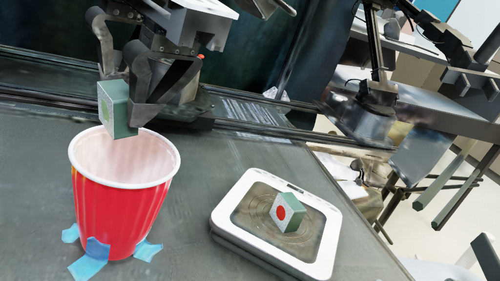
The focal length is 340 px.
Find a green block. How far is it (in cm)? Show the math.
Position in the image: (287, 216)
Edge pixels: (275, 198), (298, 226)
Span in the image = sqrt((298 - 275)^2 + (226 - 198)^2) = 36 px
Physical span ≈ 4.4 cm
Depth = focal length * physical span / span in the image = 340 * 4.4 / 36 = 41.6 cm
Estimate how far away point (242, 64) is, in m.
0.873
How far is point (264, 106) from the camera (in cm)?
87.7
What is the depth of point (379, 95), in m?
0.817
